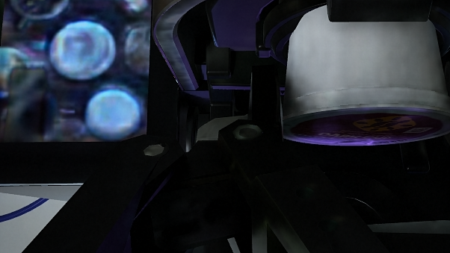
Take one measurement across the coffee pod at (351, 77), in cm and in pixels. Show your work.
Physical size ≈ 4.1 cm
Edge pixels: (286, 70), (446, 89)
Size in the image = √((446 - 286)² + (89 - 70)²) = 161 px
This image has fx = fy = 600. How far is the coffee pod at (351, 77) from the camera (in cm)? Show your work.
Depth = focal length × physical size / size in the image = 600 × 4.1 / 161 = 15.3 cm
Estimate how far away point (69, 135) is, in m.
0.224
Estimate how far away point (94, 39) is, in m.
0.232
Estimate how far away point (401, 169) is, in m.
0.227
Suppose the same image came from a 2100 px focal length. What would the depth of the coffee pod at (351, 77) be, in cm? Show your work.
Depth = focal length × physical size / size in the image = 2100 × 4.1 / 161 = 53.5 cm
